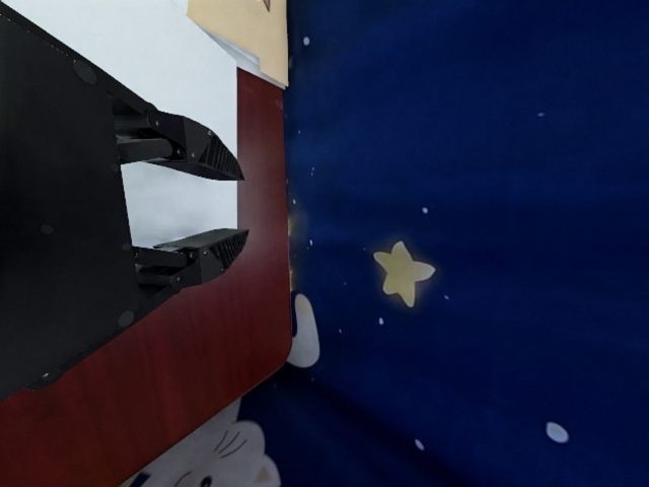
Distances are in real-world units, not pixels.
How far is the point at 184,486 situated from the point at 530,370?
37.2cm

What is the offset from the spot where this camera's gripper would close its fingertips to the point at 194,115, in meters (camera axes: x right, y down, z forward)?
(-0.054, -0.096, 0.033)

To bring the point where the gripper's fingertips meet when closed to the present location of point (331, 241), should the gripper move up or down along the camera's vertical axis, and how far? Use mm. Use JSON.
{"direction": "down", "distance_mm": 30}

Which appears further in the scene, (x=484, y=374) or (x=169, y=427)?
(x=169, y=427)

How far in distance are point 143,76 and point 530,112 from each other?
307mm

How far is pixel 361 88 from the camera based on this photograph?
0.25 meters

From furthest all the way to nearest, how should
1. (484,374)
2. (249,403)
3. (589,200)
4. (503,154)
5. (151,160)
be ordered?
(249,403) > (484,374) > (503,154) > (589,200) > (151,160)

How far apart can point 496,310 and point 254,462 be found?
31.9 centimetres

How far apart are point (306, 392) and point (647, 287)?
40.2 centimetres

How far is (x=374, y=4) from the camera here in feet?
0.73

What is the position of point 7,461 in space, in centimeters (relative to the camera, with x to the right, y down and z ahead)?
(-26.9, 18.4, 17.7)

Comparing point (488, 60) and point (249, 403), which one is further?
point (249, 403)

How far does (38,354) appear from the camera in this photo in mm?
49

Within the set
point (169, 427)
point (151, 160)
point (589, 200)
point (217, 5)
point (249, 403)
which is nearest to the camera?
point (151, 160)

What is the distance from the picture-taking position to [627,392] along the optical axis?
151 millimetres

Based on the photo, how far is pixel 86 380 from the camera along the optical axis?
206mm

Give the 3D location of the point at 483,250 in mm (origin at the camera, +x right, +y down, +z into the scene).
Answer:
(144, 6, 189)

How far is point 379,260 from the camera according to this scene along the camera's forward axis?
26.6 centimetres

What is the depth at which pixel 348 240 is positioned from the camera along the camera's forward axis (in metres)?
0.29

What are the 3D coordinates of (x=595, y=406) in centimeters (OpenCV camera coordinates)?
(21.3, 12.8, 16.3)

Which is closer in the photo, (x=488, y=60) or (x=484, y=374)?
(x=488, y=60)

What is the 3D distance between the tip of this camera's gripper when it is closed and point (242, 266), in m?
0.16

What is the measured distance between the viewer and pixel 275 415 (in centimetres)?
30.1

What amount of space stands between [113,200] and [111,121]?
2.3 centimetres

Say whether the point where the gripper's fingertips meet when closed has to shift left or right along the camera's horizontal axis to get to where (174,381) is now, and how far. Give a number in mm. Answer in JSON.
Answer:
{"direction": "left", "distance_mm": 113}

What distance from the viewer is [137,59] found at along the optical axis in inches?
6.45

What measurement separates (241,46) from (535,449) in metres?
0.53
